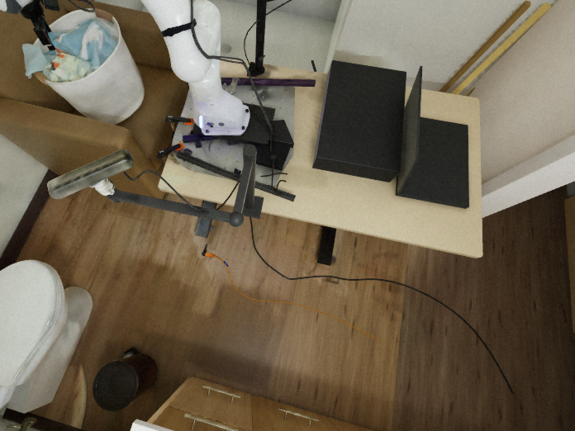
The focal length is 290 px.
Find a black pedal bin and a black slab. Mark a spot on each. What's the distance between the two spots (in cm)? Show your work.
Black pedal bin: pixel (115, 395), depth ≈ 129.3 cm
Black slab: pixel (424, 173), depth ≈ 110.5 cm
Gap across the image ≈ 157.4 cm
Depth gap = 129.3 − 110.5 = 18.8 cm
Total distance = √(gap across the image² + depth gap²) = √(157.4² + 18.8²) = 158.5 cm
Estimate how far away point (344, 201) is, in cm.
109.9
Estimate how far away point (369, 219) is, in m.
1.076
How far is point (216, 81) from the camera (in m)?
0.955
